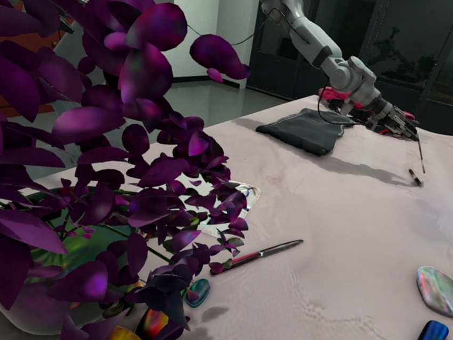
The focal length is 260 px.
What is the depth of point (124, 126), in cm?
204.9
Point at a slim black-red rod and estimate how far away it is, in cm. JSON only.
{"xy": [242, 261], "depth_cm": 44.9}
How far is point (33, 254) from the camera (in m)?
0.305
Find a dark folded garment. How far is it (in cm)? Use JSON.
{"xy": [315, 135], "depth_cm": 108.4}
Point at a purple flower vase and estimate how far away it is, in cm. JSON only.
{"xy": [90, 243], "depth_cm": 33.4}
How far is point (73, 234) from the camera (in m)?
0.291
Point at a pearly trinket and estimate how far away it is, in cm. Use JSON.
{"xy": [440, 295], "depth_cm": 44.4}
